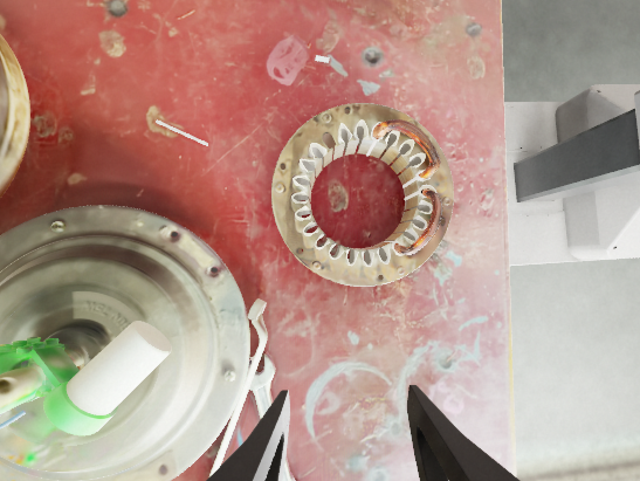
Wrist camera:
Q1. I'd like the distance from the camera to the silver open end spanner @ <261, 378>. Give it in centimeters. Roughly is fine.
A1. 26

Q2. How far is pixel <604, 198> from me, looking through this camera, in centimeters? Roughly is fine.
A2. 75

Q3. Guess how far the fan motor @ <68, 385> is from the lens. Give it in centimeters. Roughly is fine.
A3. 16

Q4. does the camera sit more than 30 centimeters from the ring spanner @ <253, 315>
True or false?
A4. False

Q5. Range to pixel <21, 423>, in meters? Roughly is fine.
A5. 0.19

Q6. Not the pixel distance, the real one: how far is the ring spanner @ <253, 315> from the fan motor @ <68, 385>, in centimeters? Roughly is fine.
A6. 11

